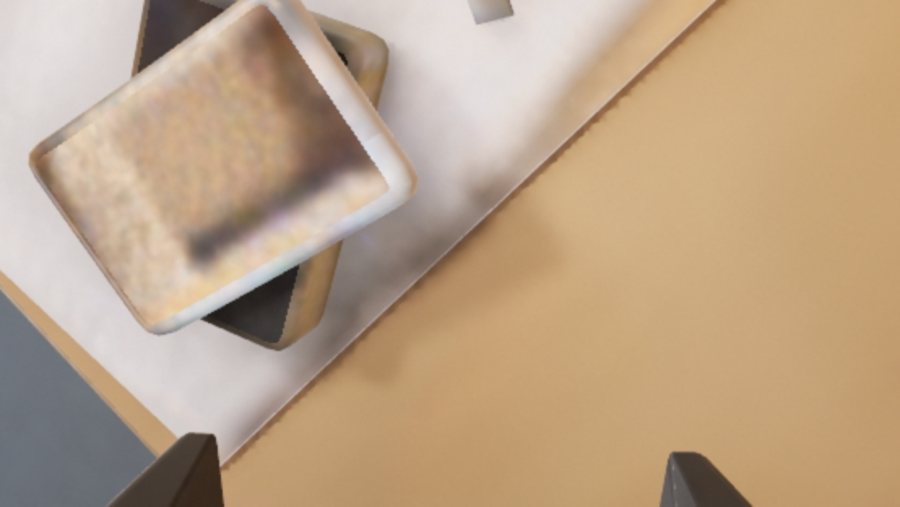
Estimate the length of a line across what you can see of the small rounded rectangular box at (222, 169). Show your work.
Real size ~ 5.6 cm
Opposite edges: (151, 64), (289, 267)
Size in the image = sqrt((289 - 151)**2 + (267 - 64)**2) = 245 px
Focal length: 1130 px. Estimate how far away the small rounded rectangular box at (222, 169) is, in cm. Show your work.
Depth = focal length * real size / size in the image = 1130 * 5.6 / 245 = 25.8 cm
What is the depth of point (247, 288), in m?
0.261
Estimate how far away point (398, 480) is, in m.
0.295
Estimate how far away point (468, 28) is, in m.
0.257
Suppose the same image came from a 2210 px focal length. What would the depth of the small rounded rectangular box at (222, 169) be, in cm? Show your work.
Depth = focal length * real size / size in the image = 2210 * 5.6 / 245 = 50.5 cm
